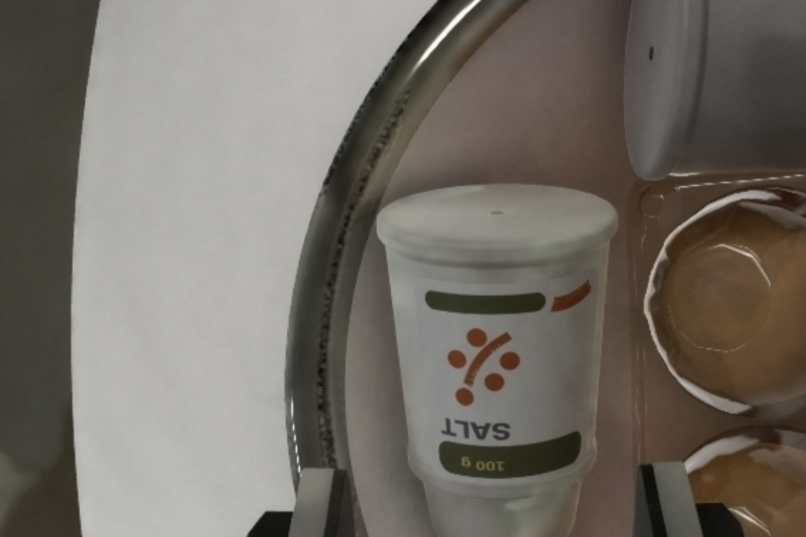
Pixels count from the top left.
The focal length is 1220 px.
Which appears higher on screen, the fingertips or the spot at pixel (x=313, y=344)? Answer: the spot at pixel (x=313, y=344)
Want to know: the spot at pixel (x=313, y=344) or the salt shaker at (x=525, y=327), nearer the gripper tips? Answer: the salt shaker at (x=525, y=327)
